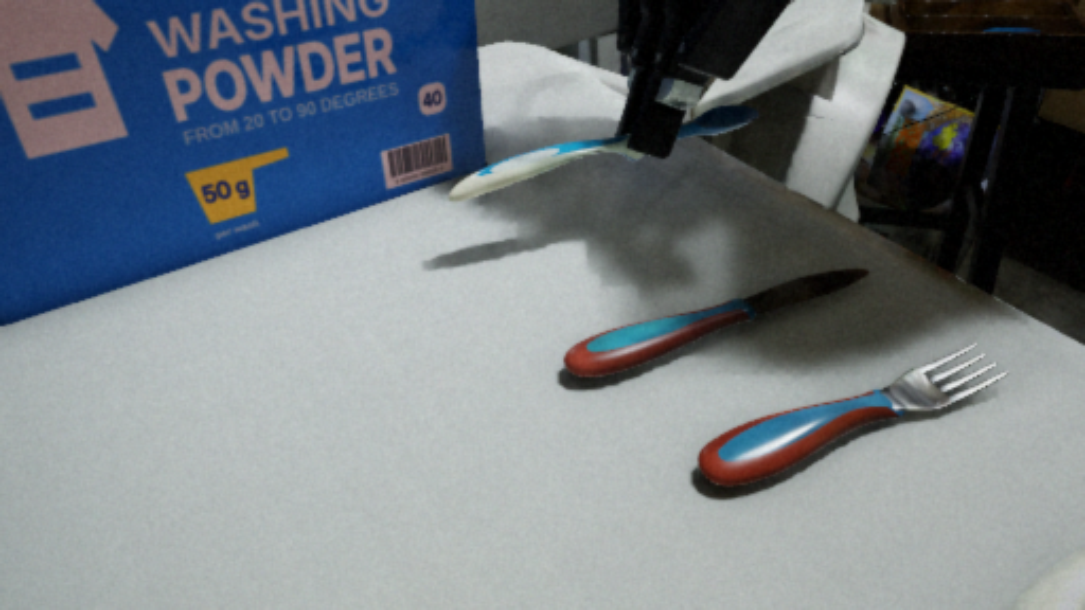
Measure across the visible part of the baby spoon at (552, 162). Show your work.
Physical size ≈ 8.6 cm
Endpoints: (456, 185), (626, 145)
Apparent size = √((626 - 456)² + (185 - 145)²) = 175 px
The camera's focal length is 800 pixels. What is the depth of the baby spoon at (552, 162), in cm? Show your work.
Depth = focal length · physical size / apparent size = 800 · 8.6 / 175 = 39.3 cm
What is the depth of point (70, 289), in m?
0.38
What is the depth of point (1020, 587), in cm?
24.7
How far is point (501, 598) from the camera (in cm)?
24.9
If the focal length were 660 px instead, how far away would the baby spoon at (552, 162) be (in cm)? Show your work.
Depth = focal length · physical size / apparent size = 660 · 8.6 / 175 = 32.4 cm
